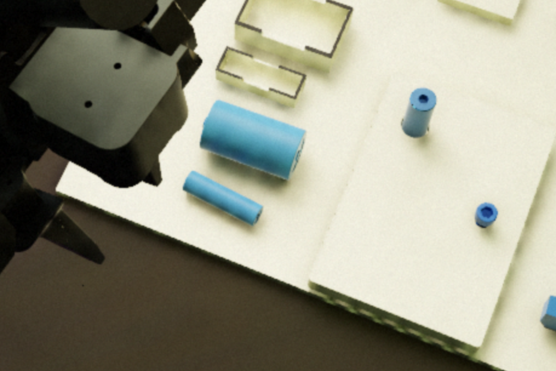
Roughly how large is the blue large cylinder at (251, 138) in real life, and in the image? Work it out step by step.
Actual size ~ 6.3 cm
Edges: (203, 121), (300, 156)
Apparent size = sqrt((300 - 203)**2 + (156 - 121)**2) = 103 px
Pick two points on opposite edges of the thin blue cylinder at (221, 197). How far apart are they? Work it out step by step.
Actual size ~ 5.1 cm
Edges: (185, 179), (259, 216)
Apparent size = sqrt((259 - 185)**2 + (216 - 179)**2) = 83 px
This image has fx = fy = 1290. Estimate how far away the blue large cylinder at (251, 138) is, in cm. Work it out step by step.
Depth = focal length * actual size / apparent size = 1290 * 6.3 / 103 = 78.9 cm
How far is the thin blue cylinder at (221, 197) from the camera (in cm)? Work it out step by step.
Depth = focal length * actual size / apparent size = 1290 * 5.1 / 83 = 79.3 cm
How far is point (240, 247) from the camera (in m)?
0.787
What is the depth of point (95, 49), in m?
0.511
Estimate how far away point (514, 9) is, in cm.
83.3
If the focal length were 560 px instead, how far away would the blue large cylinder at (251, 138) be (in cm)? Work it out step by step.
Depth = focal length * actual size / apparent size = 560 * 6.3 / 103 = 34.3 cm
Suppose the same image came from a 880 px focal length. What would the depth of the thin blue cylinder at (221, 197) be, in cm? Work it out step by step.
Depth = focal length * actual size / apparent size = 880 * 5.1 / 83 = 54.1 cm
